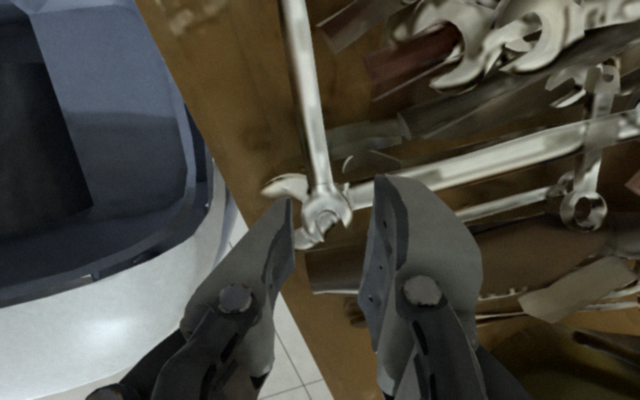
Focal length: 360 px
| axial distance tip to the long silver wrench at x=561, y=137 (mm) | 70 |
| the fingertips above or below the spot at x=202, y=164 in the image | below |
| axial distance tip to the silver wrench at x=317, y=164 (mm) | 62 |
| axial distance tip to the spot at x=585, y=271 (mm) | 45 |
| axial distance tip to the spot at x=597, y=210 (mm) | 58 |
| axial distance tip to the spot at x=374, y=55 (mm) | 87 |
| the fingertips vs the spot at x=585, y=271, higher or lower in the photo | higher |
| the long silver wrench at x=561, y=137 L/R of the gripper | right |
